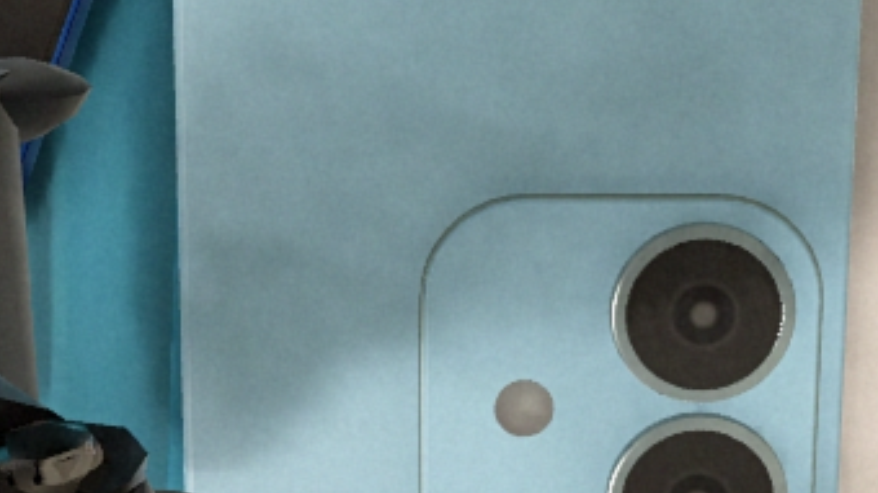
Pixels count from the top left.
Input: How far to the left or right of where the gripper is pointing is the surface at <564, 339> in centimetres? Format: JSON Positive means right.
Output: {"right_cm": 0.7}
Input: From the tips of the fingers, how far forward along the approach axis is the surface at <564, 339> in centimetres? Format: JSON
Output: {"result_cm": 0.6}
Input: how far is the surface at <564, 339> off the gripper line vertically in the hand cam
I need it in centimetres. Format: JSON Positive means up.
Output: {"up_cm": -0.8}
